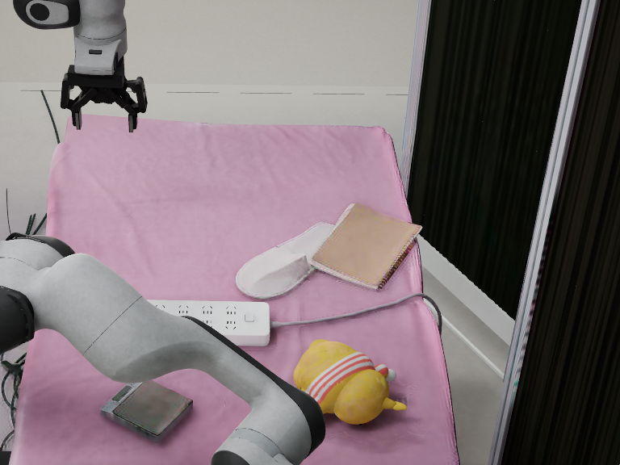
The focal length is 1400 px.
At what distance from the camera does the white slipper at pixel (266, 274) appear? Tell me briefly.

Estimated at 8.5 ft.

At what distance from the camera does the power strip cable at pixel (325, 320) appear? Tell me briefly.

Estimated at 8.3 ft.

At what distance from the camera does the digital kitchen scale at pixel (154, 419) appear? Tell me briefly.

Estimated at 7.5 ft.

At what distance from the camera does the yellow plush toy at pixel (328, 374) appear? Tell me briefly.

Estimated at 7.5 ft.

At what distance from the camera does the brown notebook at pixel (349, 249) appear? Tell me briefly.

Estimated at 8.9 ft.

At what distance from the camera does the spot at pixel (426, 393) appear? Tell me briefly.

Estimated at 7.9 ft.

